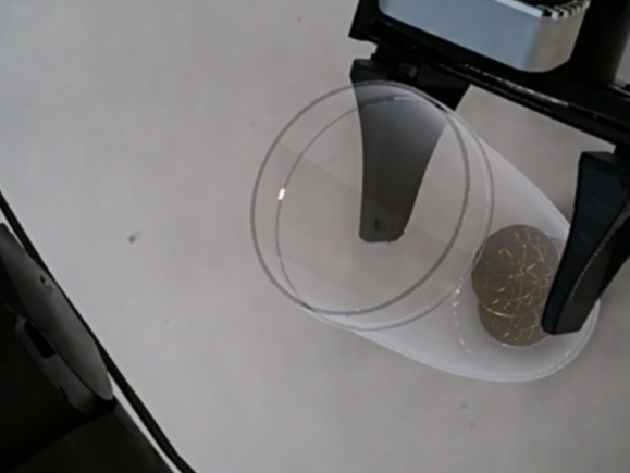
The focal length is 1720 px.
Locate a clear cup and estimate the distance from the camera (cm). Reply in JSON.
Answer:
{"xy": [461, 258], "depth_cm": 57.7}

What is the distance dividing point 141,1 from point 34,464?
41.7cm

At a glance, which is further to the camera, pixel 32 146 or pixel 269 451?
pixel 32 146

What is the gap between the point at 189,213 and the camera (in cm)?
82.1

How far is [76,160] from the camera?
86.4 centimetres

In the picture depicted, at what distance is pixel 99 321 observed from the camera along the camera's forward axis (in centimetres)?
82.9

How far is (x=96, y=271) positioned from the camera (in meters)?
0.838

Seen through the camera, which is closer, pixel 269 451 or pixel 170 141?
pixel 269 451

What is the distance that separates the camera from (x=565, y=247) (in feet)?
2.067

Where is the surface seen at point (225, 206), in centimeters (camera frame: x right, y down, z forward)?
(-4.2, -1.4, 81.2)

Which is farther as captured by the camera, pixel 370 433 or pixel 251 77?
pixel 251 77

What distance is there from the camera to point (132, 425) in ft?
1.720

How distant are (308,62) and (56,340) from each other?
1.146ft

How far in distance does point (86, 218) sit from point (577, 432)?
28.1 cm

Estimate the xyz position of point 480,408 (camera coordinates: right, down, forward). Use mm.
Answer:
(69, 72, 721)

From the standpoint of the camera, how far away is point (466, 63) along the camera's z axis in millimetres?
622

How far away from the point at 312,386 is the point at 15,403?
28.6 centimetres

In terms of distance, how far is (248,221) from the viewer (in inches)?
31.62
